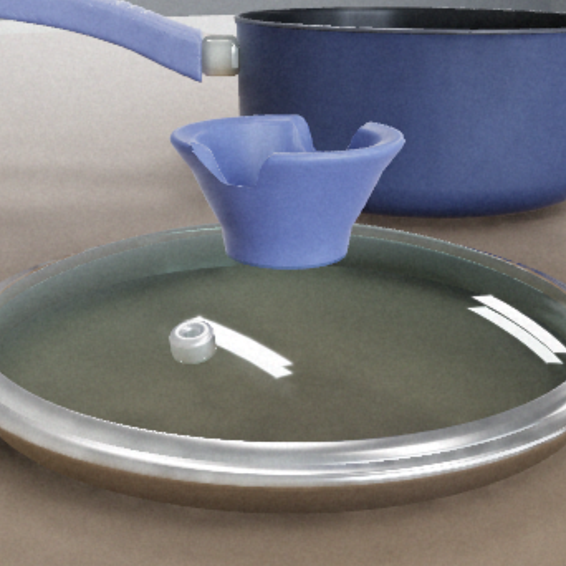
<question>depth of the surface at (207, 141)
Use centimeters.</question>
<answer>26.6</answer>
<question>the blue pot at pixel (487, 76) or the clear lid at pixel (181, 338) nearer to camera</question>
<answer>clear lid</answer>
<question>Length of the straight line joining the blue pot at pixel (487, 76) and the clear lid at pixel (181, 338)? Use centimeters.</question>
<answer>21.0</answer>
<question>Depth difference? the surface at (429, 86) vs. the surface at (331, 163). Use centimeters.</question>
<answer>15.0</answer>
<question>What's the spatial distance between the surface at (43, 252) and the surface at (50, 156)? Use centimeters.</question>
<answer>18.0</answer>
